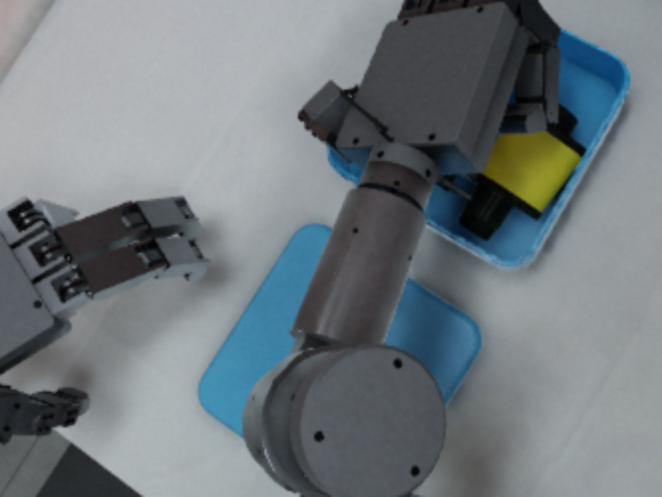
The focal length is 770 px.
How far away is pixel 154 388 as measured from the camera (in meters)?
0.699

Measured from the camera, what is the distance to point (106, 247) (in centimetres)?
57.0

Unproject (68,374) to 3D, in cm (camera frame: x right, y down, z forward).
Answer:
(-22.7, 11.1, 72.2)

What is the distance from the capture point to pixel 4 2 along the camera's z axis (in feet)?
2.408

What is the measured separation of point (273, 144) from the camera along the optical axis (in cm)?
69.6

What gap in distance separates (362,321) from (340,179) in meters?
0.286

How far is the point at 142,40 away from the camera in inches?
29.27

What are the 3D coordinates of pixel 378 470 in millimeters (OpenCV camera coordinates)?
(21, 91, 318)

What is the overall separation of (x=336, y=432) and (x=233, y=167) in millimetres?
424

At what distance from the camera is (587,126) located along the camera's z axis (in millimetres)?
619

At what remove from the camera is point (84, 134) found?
2.452 feet

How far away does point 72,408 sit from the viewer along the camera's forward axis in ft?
2.035

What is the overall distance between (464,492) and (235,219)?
303 mm

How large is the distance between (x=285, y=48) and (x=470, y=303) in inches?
11.19

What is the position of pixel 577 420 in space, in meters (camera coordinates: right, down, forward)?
(0.198, 0.138, 0.598)

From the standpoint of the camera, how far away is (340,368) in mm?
321
